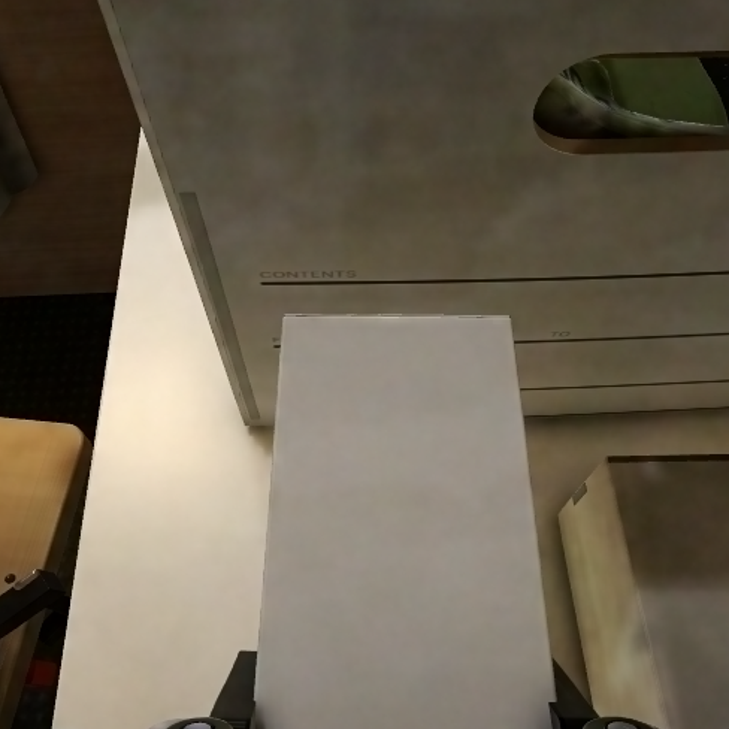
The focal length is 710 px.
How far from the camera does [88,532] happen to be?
0.329 metres

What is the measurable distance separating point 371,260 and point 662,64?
136 millimetres

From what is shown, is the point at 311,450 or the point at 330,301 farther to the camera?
the point at 330,301

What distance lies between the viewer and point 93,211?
40.36 inches

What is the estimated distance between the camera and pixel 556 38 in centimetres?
16.8

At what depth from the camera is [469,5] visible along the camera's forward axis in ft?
0.527

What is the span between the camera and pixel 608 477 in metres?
0.264

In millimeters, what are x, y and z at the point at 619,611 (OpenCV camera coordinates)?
(93, 90, 258)

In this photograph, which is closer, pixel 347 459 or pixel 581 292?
pixel 347 459

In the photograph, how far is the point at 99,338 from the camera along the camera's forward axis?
1.464 m

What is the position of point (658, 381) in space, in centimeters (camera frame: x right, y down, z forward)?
(13.5, 0.8, 32.7)

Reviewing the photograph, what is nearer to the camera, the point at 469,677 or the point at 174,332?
the point at 469,677

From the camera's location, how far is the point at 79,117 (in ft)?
2.877

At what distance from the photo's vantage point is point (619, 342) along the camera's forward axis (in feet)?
0.963

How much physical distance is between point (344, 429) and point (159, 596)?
207 mm

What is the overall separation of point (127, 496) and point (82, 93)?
0.678m

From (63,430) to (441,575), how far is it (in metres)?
0.502
